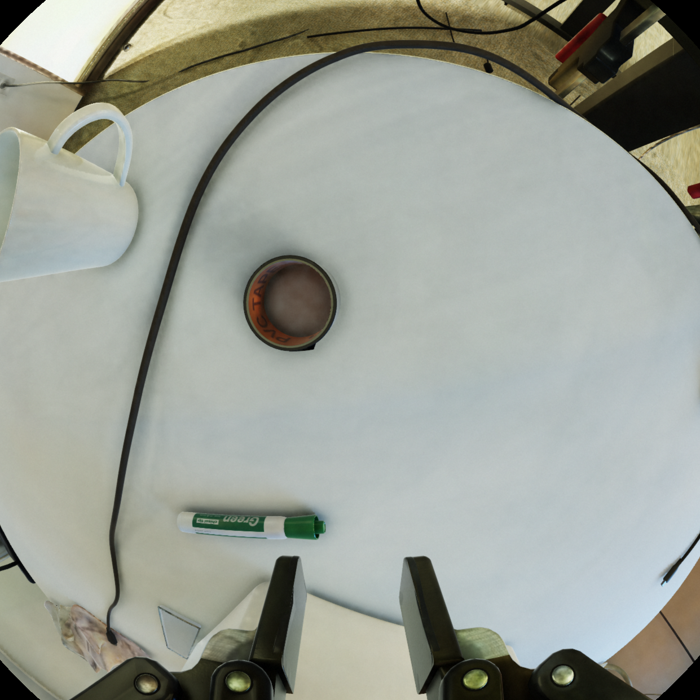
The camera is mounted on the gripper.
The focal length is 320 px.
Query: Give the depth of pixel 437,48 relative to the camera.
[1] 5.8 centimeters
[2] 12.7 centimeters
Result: 2
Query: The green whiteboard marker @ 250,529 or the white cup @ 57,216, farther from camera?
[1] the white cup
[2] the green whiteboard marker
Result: 2
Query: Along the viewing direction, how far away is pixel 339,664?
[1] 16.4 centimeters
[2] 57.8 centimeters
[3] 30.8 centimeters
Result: 1
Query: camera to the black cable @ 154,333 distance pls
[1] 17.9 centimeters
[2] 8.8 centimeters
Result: 1
